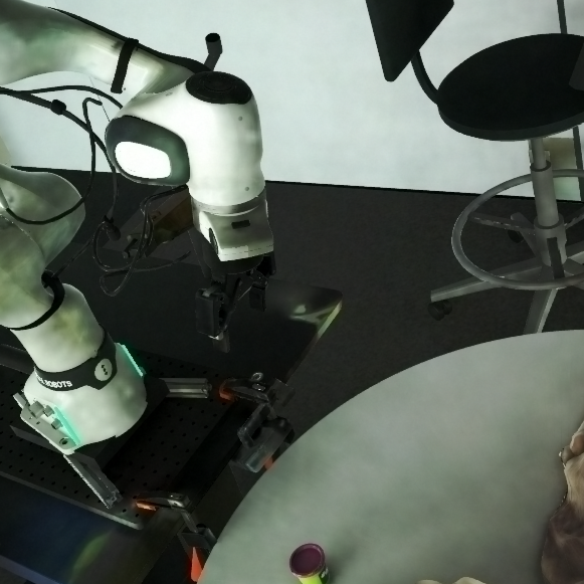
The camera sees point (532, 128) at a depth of 2.12 m.
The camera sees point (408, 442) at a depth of 1.46 m.
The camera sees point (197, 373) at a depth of 1.62 m.
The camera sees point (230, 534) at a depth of 1.43 m.
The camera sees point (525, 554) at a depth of 1.26 m.
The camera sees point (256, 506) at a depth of 1.46 m.
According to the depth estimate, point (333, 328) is 2.88 m from the camera.
